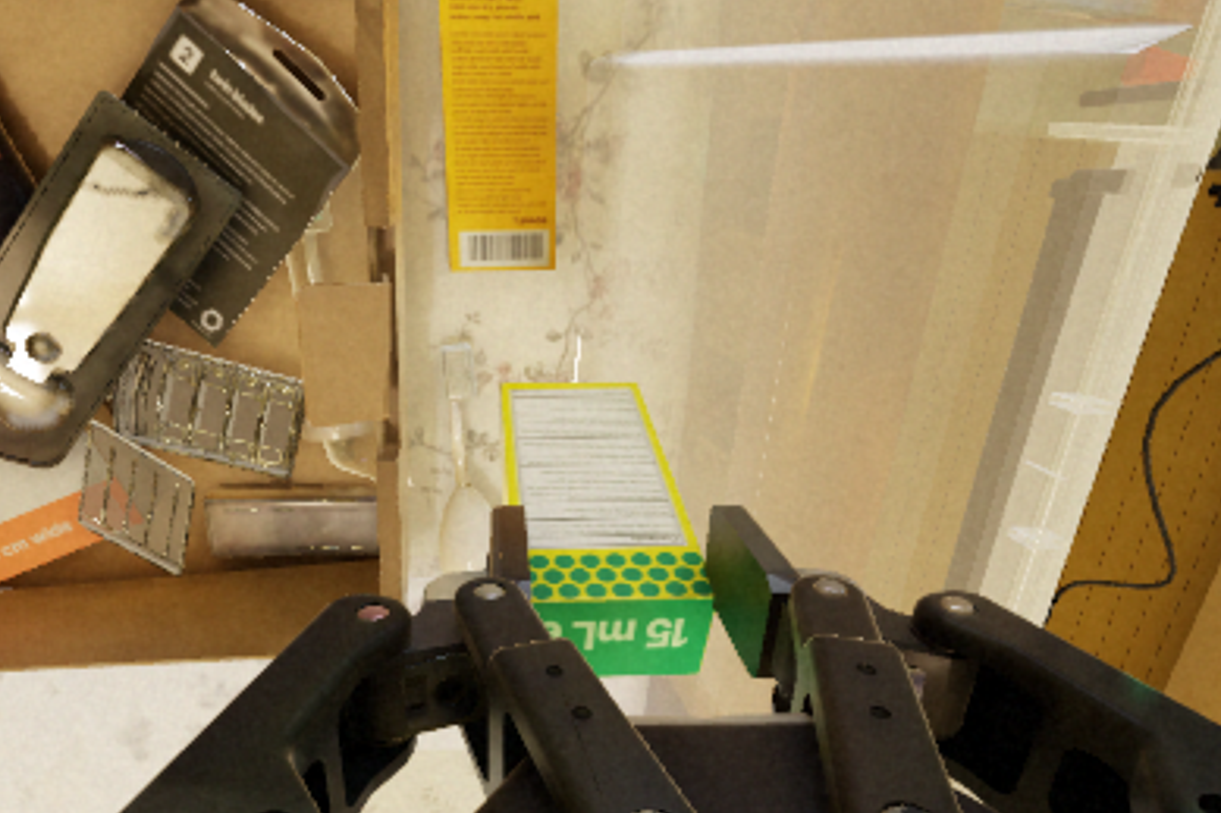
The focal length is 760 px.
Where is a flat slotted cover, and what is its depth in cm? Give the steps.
Position in the image: (152, 525)
Edges: (113, 542), (157, 458)
Size in the image = sqrt((157 - 113)^2 + (542 - 458)^2) = 95 px
Physical size ≈ 4.5 cm
Distance = focal length * physical size / size in the image = 760 * 4.5 / 95 = 36.0 cm
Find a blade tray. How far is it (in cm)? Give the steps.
Position in the image: (208, 419)
Edges: (196, 457), (221, 357)
Size in the image = sqrt((221 - 196)^2 + (457 - 357)^2) = 103 px
Physical size ≈ 4.9 cm
Distance = focal length * physical size / size in the image = 760 * 4.9 / 103 = 36.2 cm
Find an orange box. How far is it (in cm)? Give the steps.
Position in the image: (494, 26)
Edges: (440, 91), (554, 91)
Size in the image = 554 - 440 = 114 px
Physical size ≈ 4.7 cm
Distance = focal length * physical size / size in the image = 760 * 4.7 / 114 = 31.3 cm
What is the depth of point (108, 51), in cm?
32.0
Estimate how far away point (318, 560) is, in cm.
42.6
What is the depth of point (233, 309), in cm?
33.9
